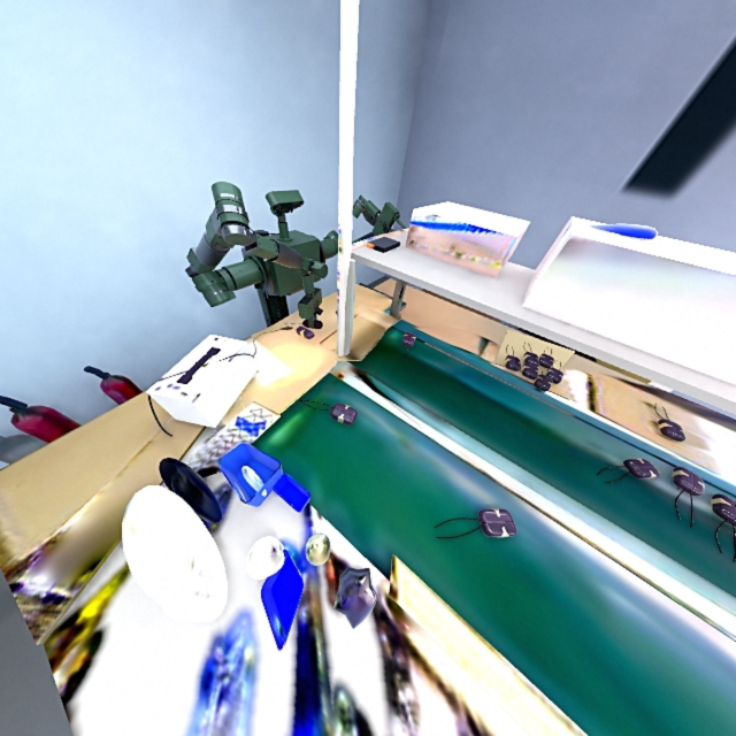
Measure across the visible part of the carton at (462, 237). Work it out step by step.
True size ≈ 36.1 cm
Edge pixels: (410, 224), (514, 250)
Apparent size = sqrt((514 - 410)^2 + (250 - 224)^2) = 107 px
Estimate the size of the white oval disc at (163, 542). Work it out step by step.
True size ≈ 28.3 cm
Edge pixels: (132, 496), (214, 619)
Apparent size = sqrt((214 - 132)^2 + (619 - 496)^2) = 148 px
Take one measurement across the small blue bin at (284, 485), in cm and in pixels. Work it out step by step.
True size ≈ 10.6 cm
Edge pixels: (278, 480), (305, 504)
Apparent size = sqrt((305 - 278)^2 + (504 - 480)^2) = 36 px
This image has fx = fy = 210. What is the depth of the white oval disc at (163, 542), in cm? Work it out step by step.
Distance from the camera = focal length * true size / apparent size = 210 * 28.3 / 148 = 40.2 cm
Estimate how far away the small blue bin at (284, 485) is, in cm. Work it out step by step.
Distance from the camera = focal length * true size / apparent size = 210 * 10.6 / 36 = 61.8 cm
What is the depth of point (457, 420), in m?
0.890
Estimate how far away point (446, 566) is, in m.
0.570
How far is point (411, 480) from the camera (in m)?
0.709
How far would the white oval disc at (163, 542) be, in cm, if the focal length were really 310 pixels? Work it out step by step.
Distance from the camera = focal length * true size / apparent size = 310 * 28.3 / 148 = 59.3 cm
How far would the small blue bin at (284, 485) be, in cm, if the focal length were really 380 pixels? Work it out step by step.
Distance from the camera = focal length * true size / apparent size = 380 * 10.6 / 36 = 111.9 cm
